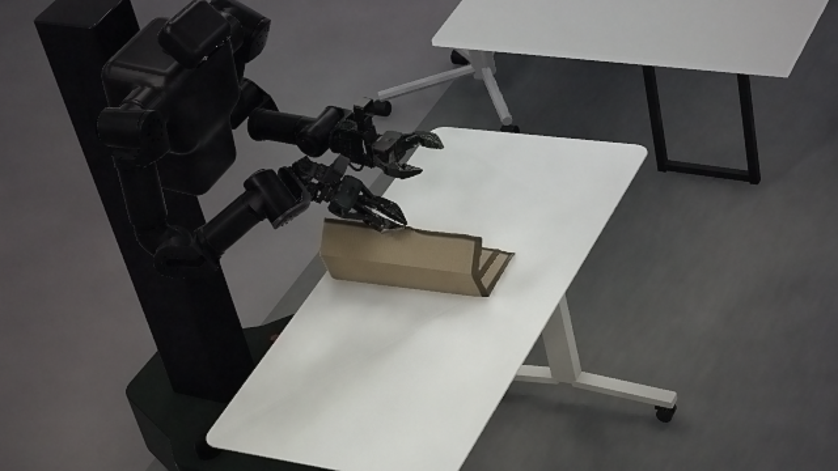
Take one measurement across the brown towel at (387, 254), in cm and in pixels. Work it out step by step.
Actual span ≈ 42.5 cm
Edges: (321, 246), (505, 269)
Span in the image = √((505 - 321)² + (269 - 246)²) = 185 px
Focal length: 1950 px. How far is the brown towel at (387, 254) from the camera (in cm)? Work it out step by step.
Distance from the camera = focal length × actual span / span in the image = 1950 × 42.5 / 185 = 448.0 cm
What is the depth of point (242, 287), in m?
5.923
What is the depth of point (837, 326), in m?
5.254
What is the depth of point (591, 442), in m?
5.080
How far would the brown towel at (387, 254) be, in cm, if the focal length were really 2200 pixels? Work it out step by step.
Distance from the camera = focal length × actual span / span in the image = 2200 × 42.5 / 185 = 505.4 cm
